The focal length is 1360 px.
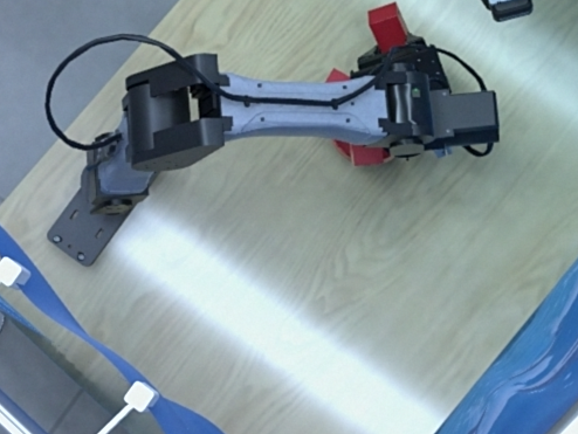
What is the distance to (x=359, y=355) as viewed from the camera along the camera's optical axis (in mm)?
1689

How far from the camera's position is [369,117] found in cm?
135.2

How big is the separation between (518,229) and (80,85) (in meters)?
1.079

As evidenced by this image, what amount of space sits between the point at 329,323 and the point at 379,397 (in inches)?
4.26

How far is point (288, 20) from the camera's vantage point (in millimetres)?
1752

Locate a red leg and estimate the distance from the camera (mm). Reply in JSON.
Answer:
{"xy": [383, 32], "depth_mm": 1578}

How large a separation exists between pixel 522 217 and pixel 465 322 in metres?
0.150

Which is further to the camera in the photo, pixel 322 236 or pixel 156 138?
pixel 322 236

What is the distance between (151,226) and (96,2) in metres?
0.931

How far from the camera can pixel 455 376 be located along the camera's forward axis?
5.519 ft

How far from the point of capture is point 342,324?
1.694 meters

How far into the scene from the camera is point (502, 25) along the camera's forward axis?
1.743m

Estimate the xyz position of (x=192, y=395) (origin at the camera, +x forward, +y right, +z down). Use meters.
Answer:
(1.687, -0.120, 0.221)

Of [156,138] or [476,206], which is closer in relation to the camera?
[156,138]

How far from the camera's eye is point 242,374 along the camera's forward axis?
66.49 inches

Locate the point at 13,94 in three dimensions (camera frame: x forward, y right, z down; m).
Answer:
(2.509, -0.514, -0.229)

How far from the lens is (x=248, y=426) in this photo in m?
1.680
